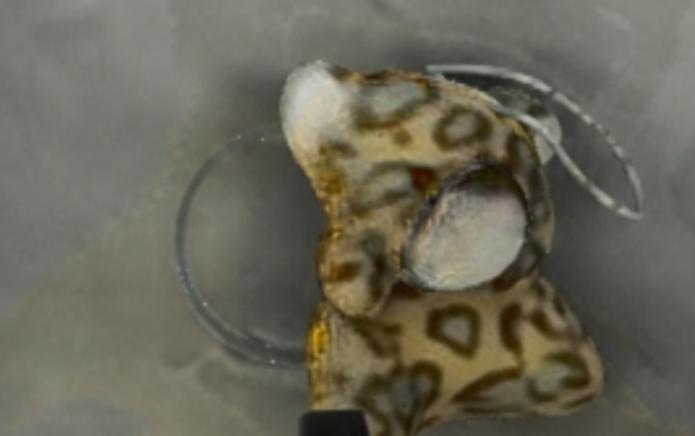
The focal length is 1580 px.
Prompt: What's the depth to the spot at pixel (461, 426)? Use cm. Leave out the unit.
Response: 27.9

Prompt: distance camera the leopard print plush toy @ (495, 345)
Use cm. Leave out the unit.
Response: 25.3

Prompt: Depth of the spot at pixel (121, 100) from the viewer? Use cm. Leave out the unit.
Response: 26.1

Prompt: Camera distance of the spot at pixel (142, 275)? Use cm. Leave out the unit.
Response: 27.0

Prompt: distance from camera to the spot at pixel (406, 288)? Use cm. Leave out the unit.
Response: 24.9

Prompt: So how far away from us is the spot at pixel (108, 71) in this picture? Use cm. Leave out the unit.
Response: 26.0

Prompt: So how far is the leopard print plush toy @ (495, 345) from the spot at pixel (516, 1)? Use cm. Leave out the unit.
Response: 5.6

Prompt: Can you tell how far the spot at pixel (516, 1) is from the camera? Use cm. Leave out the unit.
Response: 25.9

